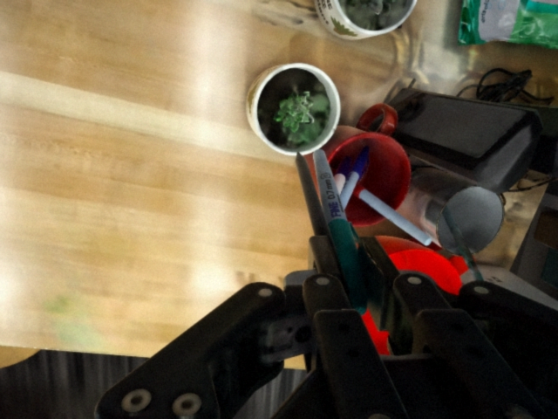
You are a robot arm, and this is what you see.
Distance, the white succulent pot at (x=300, y=110) to point (x=436, y=239) in millimeters?
180 millimeters.

distance camera the white succulent pot at (x=300, y=110)
Measure in millimeters.
360 millimeters.

Can you tell if the pen at (x=330, y=193) is more than 100 millimeters away from the camera? Write 1 for yes and 0 for no.
1

Which of these is closer to the viewer: the black speaker at (x=483, y=133) or point (x=400, y=127)?
The black speaker at (x=483, y=133).

